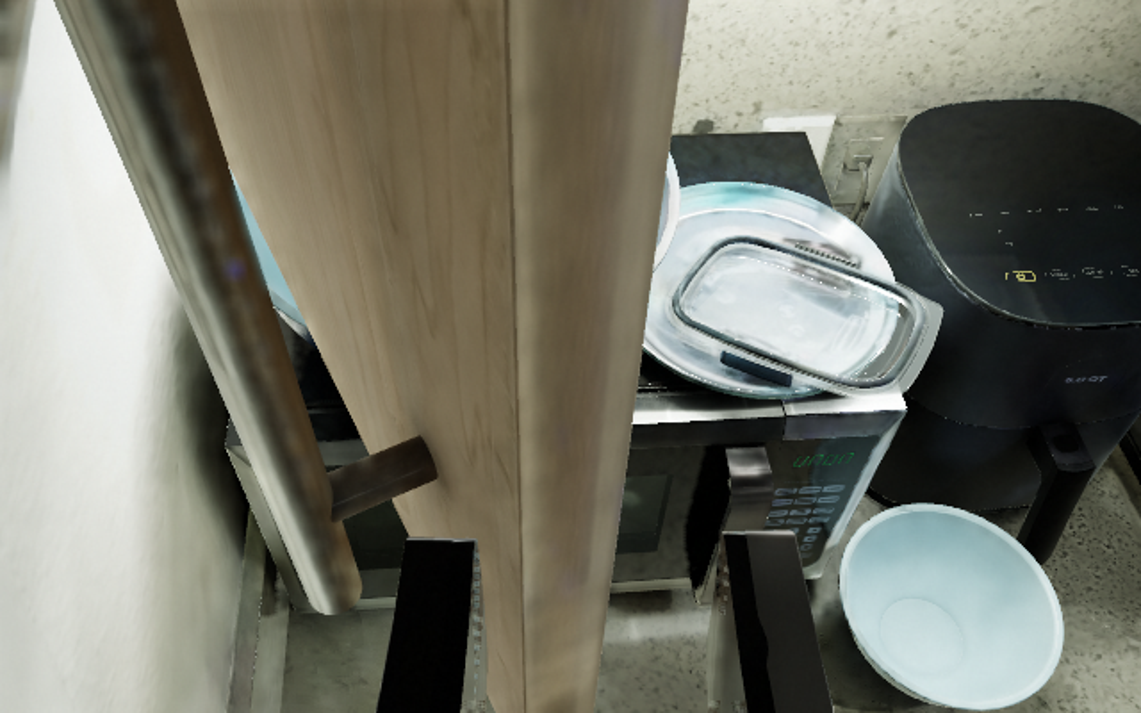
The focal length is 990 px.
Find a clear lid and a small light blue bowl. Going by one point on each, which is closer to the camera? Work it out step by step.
Clear lid: pixel (758, 319), depth ≈ 74.0 cm
Small light blue bowl: pixel (917, 598), depth ≈ 91.4 cm
Depths: 74.0 < 91.4
Closer: clear lid
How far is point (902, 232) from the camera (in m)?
0.844
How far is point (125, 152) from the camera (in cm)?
11.8
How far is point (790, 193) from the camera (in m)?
0.817
